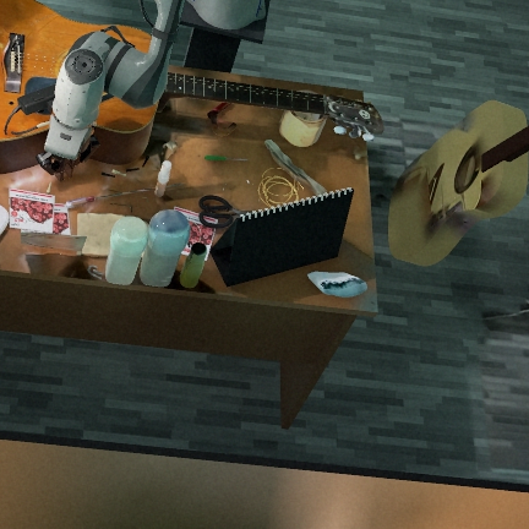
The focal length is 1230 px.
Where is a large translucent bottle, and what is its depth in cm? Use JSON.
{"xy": [167, 251], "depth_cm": 228.2}
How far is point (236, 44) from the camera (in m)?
2.899
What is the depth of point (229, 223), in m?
2.501
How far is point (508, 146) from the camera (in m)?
2.833
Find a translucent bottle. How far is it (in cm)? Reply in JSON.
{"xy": [132, 236], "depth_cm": 225.5}
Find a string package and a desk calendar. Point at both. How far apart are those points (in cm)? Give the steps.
String package: at (58, 240), depth ≈ 231.1 cm
Desk calendar: at (281, 251), depth ≈ 242.2 cm
Gap across the image ≈ 42.9 cm
Depth gap = 242.2 - 231.1 = 11.1 cm
Distance = √(gap across the image² + depth gap²) = √(42.9² + 11.1²) = 44.3 cm
